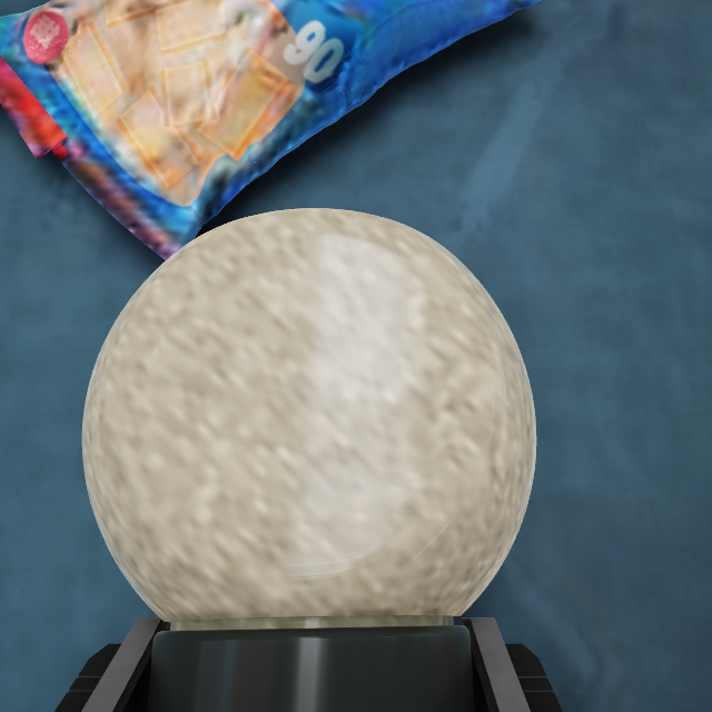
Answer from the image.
the speckled jar @ [316, 387] or the spot at pixel [585, 482] nearer to camera
The speckled jar @ [316, 387].
Check which of the spot at pixel [266, 319] and the spot at pixel [244, 155] is farther from the camera.
The spot at pixel [244, 155].
For the spot at pixel [444, 695] and the spot at pixel [526, 547], which is farther from the camera?
The spot at pixel [526, 547].
Along the viewing direction, how far away is the spot at pixel [219, 186]?
Around 21.7 cm.
Kindly provide the distance between the spot at pixel [526, 547] and the speckled jar @ [316, 387].
Around 10.9 cm.
Tell me how far into the scene the spot at pixel [681, 334] sits, measured from the camera.
Around 22.1 cm.
how far away is the spot at pixel [266, 319] from the spot at pixel [219, 186]
Around 10.7 cm.
